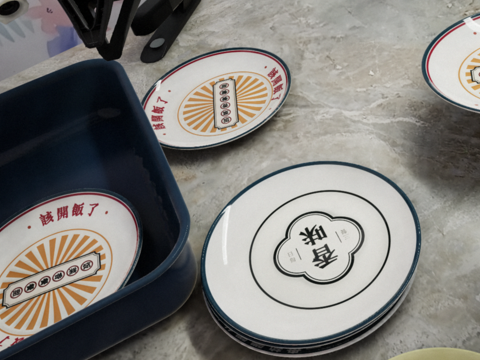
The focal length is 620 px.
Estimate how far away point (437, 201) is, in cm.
54.2
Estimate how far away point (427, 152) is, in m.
0.589
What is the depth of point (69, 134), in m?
0.731
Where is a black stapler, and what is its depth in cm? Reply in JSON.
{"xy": [174, 8], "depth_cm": 86.0}
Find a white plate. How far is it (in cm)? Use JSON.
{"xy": [479, 56], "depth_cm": 59.3}
